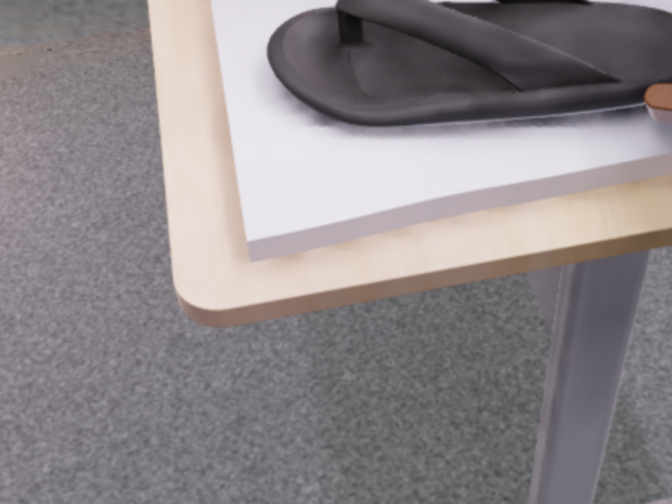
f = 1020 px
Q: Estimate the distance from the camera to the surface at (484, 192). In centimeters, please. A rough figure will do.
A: 61 centimeters
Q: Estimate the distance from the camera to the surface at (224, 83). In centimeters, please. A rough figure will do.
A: 69 centimeters
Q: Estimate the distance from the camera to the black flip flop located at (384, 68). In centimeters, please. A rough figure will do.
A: 66 centimeters
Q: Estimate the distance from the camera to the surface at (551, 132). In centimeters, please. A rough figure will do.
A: 63 centimeters
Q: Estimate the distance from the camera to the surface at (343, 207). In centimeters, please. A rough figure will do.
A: 60 centimeters
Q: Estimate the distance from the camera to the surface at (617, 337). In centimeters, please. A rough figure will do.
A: 79 centimeters
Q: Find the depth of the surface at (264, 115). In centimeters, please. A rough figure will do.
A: 66 centimeters
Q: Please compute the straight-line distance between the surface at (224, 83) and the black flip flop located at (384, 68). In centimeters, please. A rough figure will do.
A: 11 centimeters
